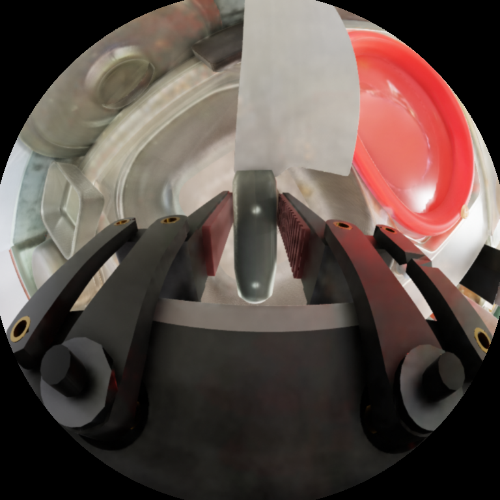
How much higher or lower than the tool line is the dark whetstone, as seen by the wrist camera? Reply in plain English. In the tool frame, the dark whetstone's up/down displacement from the approach line is 16.6 cm up.
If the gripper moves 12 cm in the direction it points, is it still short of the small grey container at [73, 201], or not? No.
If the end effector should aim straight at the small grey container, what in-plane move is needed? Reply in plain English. The end effector points straight at the small grey container after shifting 29.2 cm to the left and 1.7 cm up.
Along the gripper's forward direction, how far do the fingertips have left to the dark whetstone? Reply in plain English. Depth-wise, along the approach, the dark whetstone lies in front of the fingers by 7.3 cm.
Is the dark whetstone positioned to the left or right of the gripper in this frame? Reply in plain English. To center on the dark whetstone, the arm must translate left.
